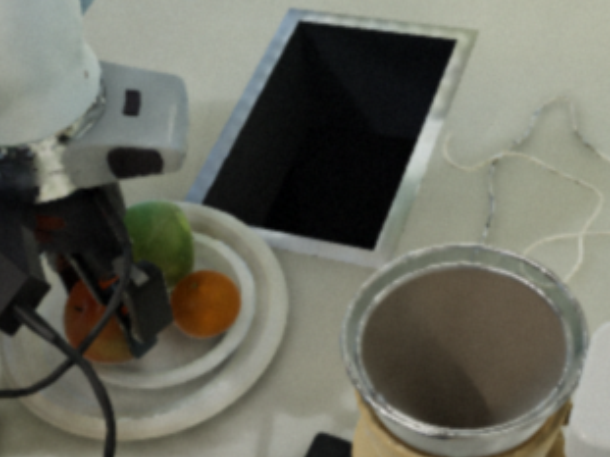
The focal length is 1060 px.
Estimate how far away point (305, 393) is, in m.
0.764
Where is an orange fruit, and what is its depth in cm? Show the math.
Pixel: (214, 308)
Edge pixels: (205, 269), (205, 336)
Apparent size = 336 − 269 = 67 px
Real size ≈ 5.0 cm
Depth = focal length × real size / apparent size = 1060 × 5.0 / 67 = 79.1 cm
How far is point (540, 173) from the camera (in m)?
0.851
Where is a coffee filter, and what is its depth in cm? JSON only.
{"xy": [514, 352], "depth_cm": 51.3}
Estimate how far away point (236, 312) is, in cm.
78.2
